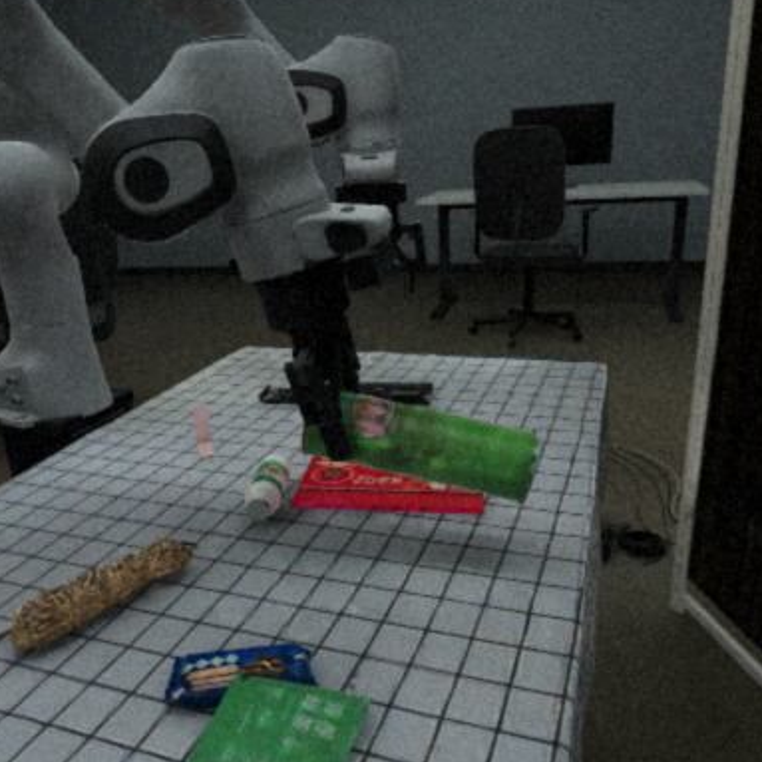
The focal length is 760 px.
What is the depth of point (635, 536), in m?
2.12
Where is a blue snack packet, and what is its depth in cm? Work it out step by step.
Position in the image: (209, 685)
Opposite edges: (169, 685), (310, 668)
Span in pixels = √((310 − 169)² + (685 − 668)²) = 142 px
True span ≈ 10.3 cm
Depth = focal length × true span ÷ span in pixels = 760 × 10.3 ÷ 142 = 55.1 cm
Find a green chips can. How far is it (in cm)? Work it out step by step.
Position in the image: (484, 462)
Opposite edges: (348, 430), (534, 468)
Span in pixels = √((534 − 348)² + (468 − 430)²) = 190 px
True span ≈ 16.1 cm
Depth = focal length × true span ÷ span in pixels = 760 × 16.1 ÷ 190 = 64.4 cm
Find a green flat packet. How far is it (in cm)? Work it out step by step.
Position in the image: (315, 751)
Opposite edges: (213, 717), (350, 750)
Span in pixels = √((350 − 213)² + (750 − 717)²) = 141 px
True span ≈ 9.6 cm
Depth = focal length × true span ÷ span in pixels = 760 × 9.6 ÷ 141 = 51.7 cm
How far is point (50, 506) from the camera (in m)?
0.88
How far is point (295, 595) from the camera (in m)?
0.68
